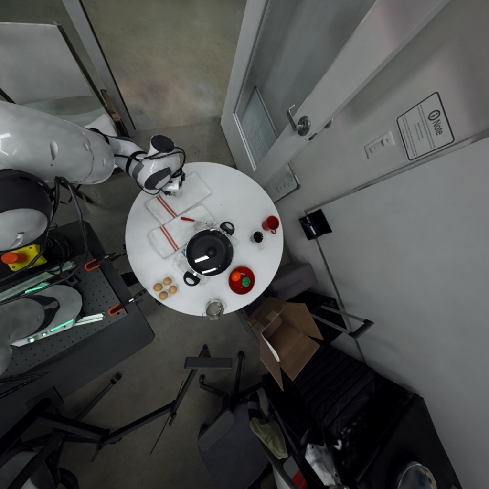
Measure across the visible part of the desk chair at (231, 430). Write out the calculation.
True size: about 50.1 cm
Opposite edges: (197, 440), (268, 420)
Size in pixels = sqrt((268 - 197)^2 + (440 - 420)^2) = 74 px
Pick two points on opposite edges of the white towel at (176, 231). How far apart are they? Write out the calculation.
True size: about 35.0 cm
Opposite edges: (153, 248), (208, 211)
Size in pixels = sqrt((208 - 153)^2 + (248 - 211)^2) = 66 px
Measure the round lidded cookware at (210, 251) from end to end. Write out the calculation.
True size: about 24.4 cm
Opposite edges: (192, 270), (227, 235)
Size in pixels = sqrt((227 - 192)^2 + (270 - 235)^2) = 49 px
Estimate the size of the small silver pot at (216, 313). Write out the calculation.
True size: about 10.0 cm
Opposite edges: (205, 307), (222, 314)
Size in pixels = sqrt((222 - 205)^2 + (314 - 307)^2) = 18 px
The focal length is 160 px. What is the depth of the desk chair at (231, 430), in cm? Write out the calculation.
Distance from the camera = focal length * true size / size in pixels = 160 * 50.1 / 74 = 108.3 cm
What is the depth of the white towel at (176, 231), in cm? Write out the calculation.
Distance from the camera = focal length * true size / size in pixels = 160 * 35.0 / 66 = 84.8 cm
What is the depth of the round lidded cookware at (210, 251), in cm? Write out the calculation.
Distance from the camera = focal length * true size / size in pixels = 160 * 24.4 / 49 = 79.7 cm
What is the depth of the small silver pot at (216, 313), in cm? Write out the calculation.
Distance from the camera = focal length * true size / size in pixels = 160 * 10.0 / 18 = 88.9 cm
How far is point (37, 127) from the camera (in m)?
0.231
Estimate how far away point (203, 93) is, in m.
1.755
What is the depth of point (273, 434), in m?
0.802
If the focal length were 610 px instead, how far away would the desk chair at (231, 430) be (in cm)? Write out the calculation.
Distance from the camera = focal length * true size / size in pixels = 610 * 50.1 / 74 = 413.0 cm
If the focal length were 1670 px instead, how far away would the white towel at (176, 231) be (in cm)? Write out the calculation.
Distance from the camera = focal length * true size / size in pixels = 1670 * 35.0 / 66 = 885.6 cm
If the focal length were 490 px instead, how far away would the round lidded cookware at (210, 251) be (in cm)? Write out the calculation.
Distance from the camera = focal length * true size / size in pixels = 490 * 24.4 / 49 = 244.0 cm
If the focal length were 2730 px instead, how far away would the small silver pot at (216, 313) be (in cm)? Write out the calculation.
Distance from the camera = focal length * true size / size in pixels = 2730 * 10.0 / 18 = 1516.7 cm
